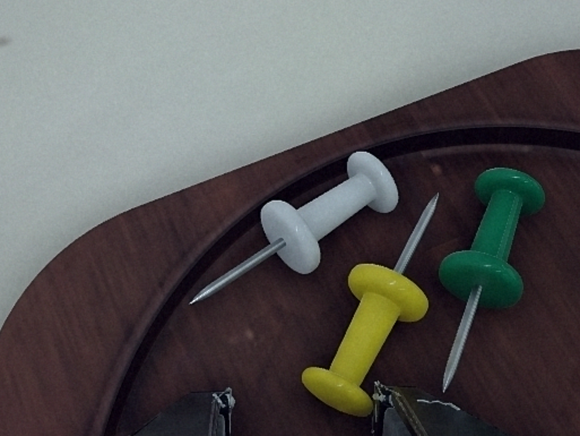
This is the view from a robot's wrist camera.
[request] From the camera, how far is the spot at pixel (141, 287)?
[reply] Close to 8.5 cm.
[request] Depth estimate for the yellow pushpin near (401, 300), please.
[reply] Its depth is about 8.1 cm.
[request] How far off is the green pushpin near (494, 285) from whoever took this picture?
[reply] 8.4 cm from the camera.
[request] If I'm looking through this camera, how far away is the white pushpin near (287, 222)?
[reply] It's roughly 8.3 cm from the lens.
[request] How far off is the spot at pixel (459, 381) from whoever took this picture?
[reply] 8.5 cm.
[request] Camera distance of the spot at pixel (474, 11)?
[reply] It's 12.1 cm away.
